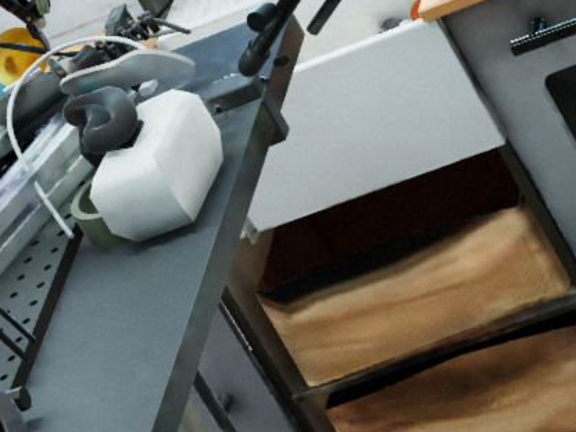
Input: does pixel x=479, y=156 sit further than 1.5 metres away from the lens
Output: Yes
Input: Estimate how far from the lens pixel x=354, y=245 is. Report lengths in m. Number only.
Output: 3.5
Input: I'd like the distance from the camera to pixel x=464, y=221. Report lengths in m. Number only.
Output: 3.2
Input: how far away is pixel x=294, y=350 from the camera in this shot
Report lengths in m. Number only.
Output: 3.3
